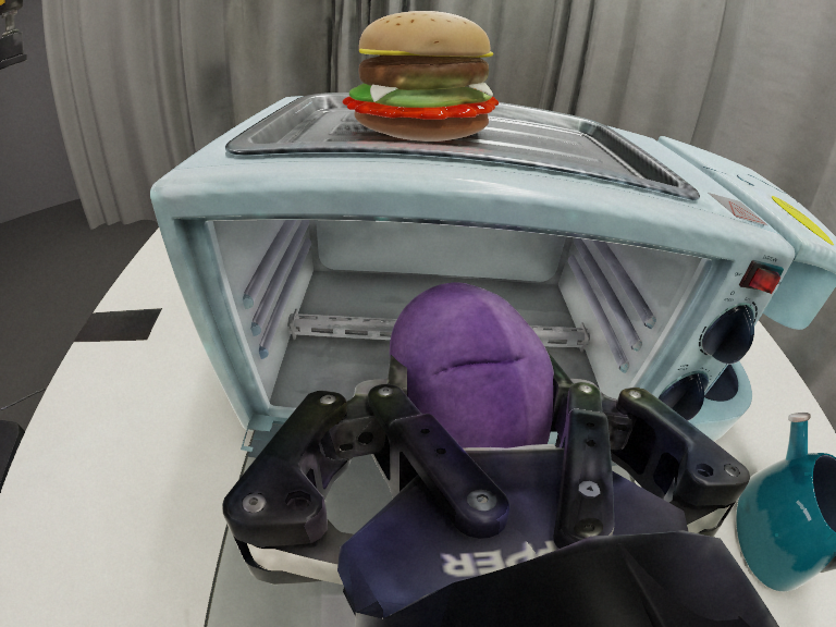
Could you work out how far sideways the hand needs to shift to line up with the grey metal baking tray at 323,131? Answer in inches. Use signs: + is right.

-3

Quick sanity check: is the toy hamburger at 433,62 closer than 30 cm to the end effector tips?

Yes.

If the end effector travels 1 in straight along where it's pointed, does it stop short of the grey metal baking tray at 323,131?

Yes.

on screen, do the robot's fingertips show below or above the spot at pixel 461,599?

Above.

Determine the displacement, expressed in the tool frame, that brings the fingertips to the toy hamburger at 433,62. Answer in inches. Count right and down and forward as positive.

-1, -5, 1

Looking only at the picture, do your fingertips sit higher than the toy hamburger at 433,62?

No.

